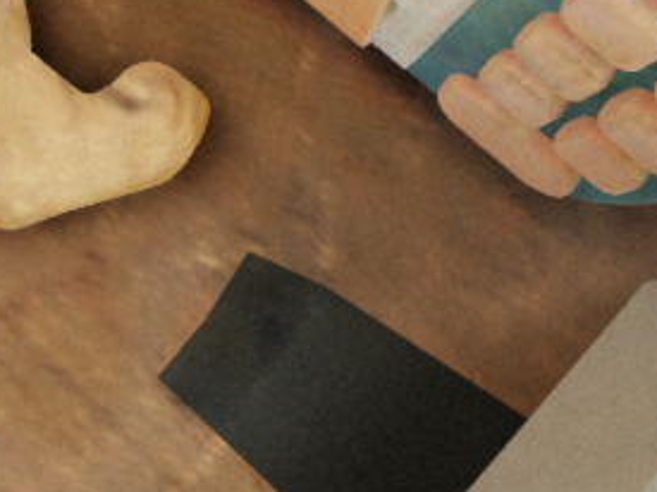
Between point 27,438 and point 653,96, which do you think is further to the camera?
point 27,438

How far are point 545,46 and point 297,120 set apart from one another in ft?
0.27

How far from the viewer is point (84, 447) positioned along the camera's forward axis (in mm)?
248

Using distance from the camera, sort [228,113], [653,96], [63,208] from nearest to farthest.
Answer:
[653,96], [63,208], [228,113]

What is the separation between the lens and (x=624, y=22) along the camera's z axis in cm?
17.6

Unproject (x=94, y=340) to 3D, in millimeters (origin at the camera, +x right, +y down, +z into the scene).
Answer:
(-55, 22, 251)

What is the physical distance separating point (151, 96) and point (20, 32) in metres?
0.04

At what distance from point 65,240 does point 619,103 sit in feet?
0.42

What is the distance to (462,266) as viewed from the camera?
26.8cm

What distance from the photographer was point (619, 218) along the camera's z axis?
0.28 meters

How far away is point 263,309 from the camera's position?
0.26 meters

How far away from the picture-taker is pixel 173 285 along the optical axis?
0.839ft

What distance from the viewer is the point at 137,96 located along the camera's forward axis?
23.4 cm

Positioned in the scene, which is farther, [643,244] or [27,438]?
[643,244]

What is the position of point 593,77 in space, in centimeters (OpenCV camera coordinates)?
(4.6, -3.0, 19.7)

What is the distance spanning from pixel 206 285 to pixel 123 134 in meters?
0.04

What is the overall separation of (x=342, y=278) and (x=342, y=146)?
0.03 meters

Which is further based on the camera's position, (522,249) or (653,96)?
(522,249)

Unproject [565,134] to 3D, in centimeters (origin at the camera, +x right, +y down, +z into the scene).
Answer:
(4.7, -2.2, 22.5)

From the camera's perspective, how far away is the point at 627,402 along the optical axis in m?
0.23

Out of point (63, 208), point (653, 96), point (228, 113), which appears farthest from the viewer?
point (228, 113)

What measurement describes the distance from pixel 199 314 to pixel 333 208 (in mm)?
41

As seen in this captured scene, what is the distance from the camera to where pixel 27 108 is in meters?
0.23
